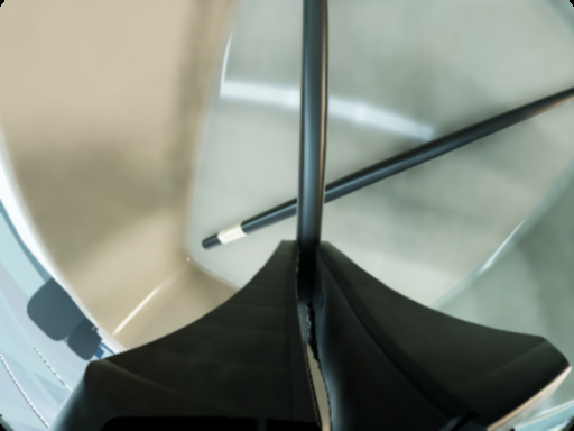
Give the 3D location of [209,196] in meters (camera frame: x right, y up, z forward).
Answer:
(-0.045, 0.011, 0.135)

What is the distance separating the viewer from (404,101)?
0.077m

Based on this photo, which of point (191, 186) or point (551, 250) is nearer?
point (551, 250)

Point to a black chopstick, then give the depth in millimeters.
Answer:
(481,127), 66 millimeters

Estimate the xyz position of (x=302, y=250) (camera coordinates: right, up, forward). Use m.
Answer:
(0.004, -0.010, 0.068)

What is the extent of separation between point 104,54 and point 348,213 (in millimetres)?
116

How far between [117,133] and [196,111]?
0.040 meters

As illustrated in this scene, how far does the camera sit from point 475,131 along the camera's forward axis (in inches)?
2.68

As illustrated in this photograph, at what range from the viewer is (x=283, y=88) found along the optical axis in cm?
8.9

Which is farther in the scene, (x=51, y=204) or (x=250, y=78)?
(x=250, y=78)

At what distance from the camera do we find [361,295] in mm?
39

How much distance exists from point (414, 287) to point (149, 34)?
0.563ft

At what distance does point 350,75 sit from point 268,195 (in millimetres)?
69

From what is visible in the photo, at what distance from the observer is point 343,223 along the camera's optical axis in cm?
11.7

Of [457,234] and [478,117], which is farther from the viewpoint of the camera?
[457,234]

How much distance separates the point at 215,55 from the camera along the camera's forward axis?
0.084 metres

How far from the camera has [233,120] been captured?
0.104 meters

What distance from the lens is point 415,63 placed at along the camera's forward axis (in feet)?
0.222
